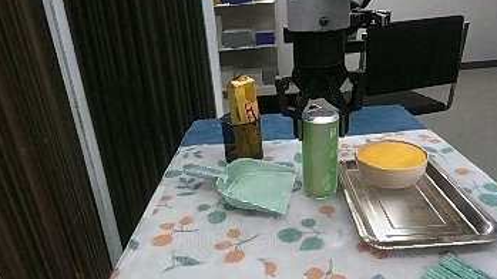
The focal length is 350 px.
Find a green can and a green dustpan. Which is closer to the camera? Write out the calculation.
Green can: pixel (312, 123), depth ≈ 52.8 cm
Green dustpan: pixel (262, 185), depth ≈ 62.5 cm
Compare the depths: 52.8 < 62.5
Closer: green can
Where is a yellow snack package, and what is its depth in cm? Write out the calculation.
Pixel: (239, 98)
Opposite edges: (239, 75), (245, 122)
Span in the image = sqrt((245 - 239)^2 + (122 - 75)^2) = 47 px
Actual span ≈ 9.7 cm
Depth = focal length * actual span / span in the image = 350 * 9.7 / 47 = 72.2 cm
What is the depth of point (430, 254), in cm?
44.7
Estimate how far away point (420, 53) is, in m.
1.49
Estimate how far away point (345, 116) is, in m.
0.54
